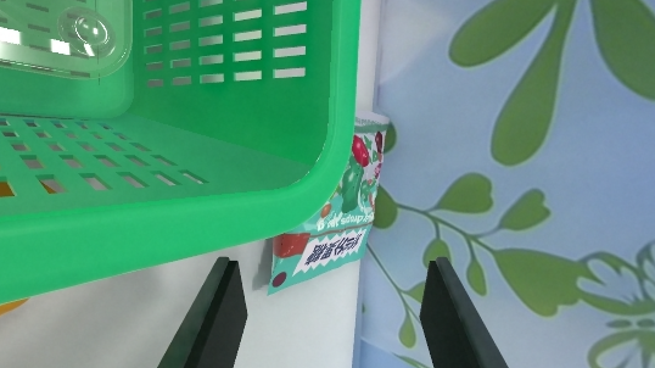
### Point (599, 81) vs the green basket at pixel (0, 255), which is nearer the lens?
The green basket at pixel (0, 255)

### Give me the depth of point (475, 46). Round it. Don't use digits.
Twenty-five centimetres

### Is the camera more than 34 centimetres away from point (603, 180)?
No

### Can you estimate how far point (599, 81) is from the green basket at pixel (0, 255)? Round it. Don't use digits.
Twenty-nine centimetres

